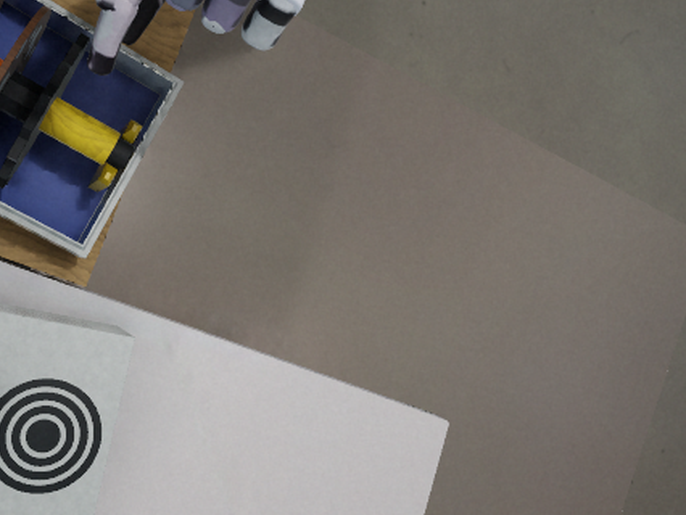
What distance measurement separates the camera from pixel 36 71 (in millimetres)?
581

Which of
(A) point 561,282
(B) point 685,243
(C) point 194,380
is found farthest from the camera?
(B) point 685,243

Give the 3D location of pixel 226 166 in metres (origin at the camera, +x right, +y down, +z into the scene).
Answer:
(-0.190, -0.148, 1.411)

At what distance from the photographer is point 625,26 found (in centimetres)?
169.9

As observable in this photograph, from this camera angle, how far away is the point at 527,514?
162.8 cm

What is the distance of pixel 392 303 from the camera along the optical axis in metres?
1.523

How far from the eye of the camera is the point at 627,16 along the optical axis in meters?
1.701

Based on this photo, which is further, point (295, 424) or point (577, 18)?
point (577, 18)

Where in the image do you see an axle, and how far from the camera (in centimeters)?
(74,129), 52.4 centimeters

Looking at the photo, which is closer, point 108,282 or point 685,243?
point 108,282

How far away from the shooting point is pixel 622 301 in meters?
1.702

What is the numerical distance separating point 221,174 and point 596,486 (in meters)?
0.923

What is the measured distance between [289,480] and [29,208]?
274 mm

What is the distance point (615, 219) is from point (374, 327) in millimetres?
539

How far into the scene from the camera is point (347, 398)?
0.676m

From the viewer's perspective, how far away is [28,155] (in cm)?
58.0

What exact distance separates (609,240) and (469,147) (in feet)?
1.134

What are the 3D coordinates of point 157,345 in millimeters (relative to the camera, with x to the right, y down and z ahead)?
(-133, 63, 622)
